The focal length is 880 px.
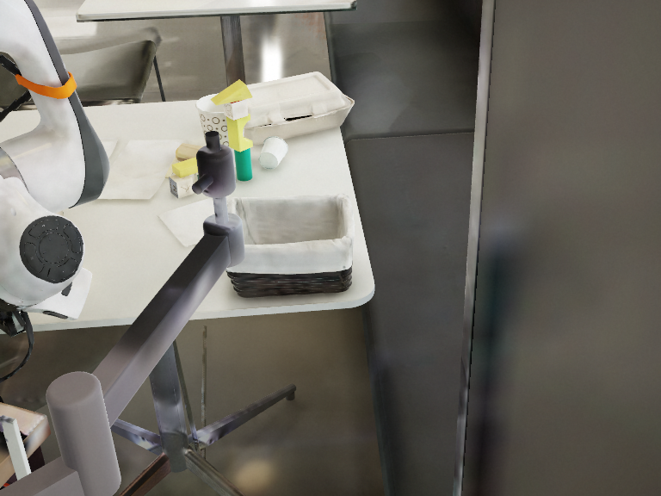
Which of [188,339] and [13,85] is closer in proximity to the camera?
[188,339]

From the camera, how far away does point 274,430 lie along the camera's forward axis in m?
2.061

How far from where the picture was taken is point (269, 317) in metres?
2.443

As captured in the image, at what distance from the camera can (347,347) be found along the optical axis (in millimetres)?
2318

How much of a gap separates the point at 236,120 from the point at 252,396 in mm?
900

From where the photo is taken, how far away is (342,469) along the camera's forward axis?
6.387 ft

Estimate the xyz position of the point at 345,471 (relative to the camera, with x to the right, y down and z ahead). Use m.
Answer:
(0.033, 0.491, 1.942)

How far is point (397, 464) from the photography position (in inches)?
51.98

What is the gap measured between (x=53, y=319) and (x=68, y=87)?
0.393 meters

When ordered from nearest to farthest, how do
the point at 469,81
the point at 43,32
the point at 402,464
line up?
the point at 43,32
the point at 402,464
the point at 469,81

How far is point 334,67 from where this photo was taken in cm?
273.6

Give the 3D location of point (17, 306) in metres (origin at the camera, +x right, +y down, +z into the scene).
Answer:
(-0.363, 0.067, 1.026)

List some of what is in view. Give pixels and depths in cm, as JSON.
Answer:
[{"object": "small white container", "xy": [271, 148], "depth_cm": 156.4}, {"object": "letter cube", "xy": [182, 184], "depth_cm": 148.8}, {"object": "yellow block", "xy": [192, 165], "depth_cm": 150.0}, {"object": "basket", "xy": [303, 238], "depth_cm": 133.5}, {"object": "green block", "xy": [243, 173], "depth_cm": 153.4}]

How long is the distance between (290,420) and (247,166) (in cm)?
78.3

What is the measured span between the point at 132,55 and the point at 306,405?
1351 millimetres

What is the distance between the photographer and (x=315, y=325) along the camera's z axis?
7.883 ft

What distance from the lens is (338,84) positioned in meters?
2.606

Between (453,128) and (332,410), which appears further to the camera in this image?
(453,128)
